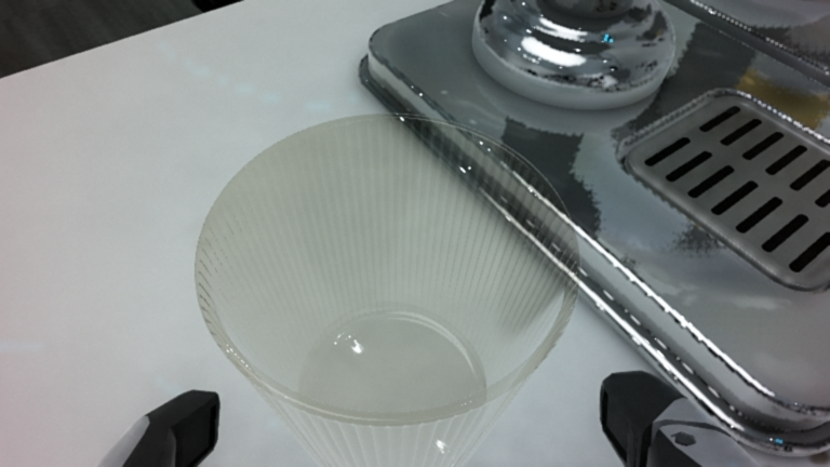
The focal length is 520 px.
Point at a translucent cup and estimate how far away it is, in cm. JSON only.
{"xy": [345, 299], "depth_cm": 20.0}
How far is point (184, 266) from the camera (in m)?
0.23
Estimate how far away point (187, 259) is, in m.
0.24
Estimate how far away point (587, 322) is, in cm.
22.4
